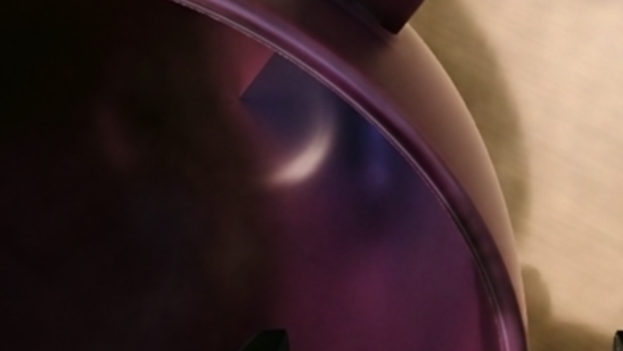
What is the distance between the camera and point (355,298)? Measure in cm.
16.5 centimeters or so.

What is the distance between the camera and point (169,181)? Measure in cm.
17.8 centimeters or so.

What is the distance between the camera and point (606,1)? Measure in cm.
27.9 centimeters or so.

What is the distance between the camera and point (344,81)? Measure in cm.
9.1 centimeters or so.

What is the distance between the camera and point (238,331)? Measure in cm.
17.3 centimeters or so.

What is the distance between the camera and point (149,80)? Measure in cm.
17.1 centimeters or so.

